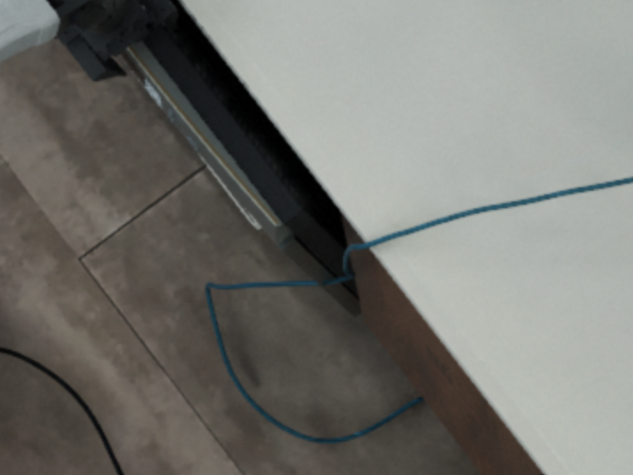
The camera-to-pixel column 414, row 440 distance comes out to 17.7 ft.
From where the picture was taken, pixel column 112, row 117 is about 18.1 ft away.
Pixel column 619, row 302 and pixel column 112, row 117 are 3.8 ft apart.
